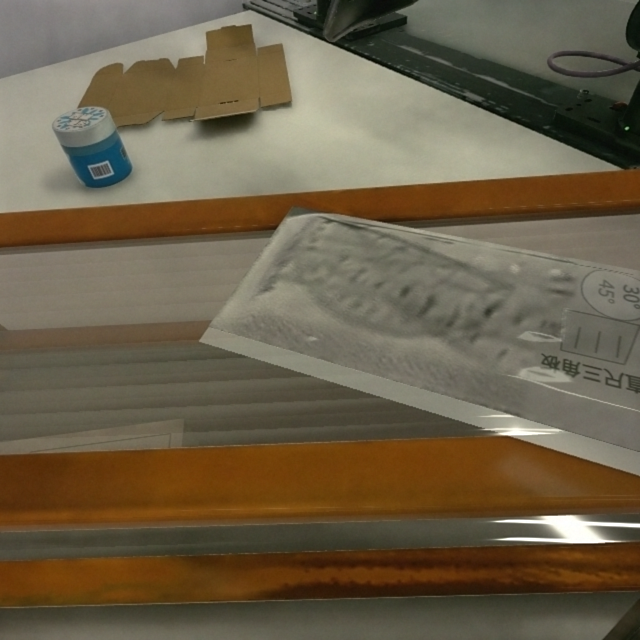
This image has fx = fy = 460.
**Estimate the real-world distance between the point at (53, 627) and the brown cardboard box located at (266, 81). Use cm.**
Looks like 71.1 cm.

**Along the viewing direction, how far away is the clear plastic package located at (418, 329)? Use cm.**
It's roughly 15.5 cm from the lens.

**What is the distance between the camera and the point at (291, 590)? Use cm.**
Roughly 22.8 cm.

**The blue round jar located at (112, 167) vs the brown cardboard box located at (266, 81), which is nearer the lens?**
Closer: the blue round jar

**What's the range from the camera to the point at (53, 627)? Use cm.**
The point at (53, 627) sits about 24.7 cm away.

**How far is the point at (608, 482) from me, looking through this camera? Use cm.**
I'd say 12.2 cm.

**Checking: how far is the point at (311, 221) from the clear plastic package located at (418, 329)? Use cm.**
Around 7.2 cm.

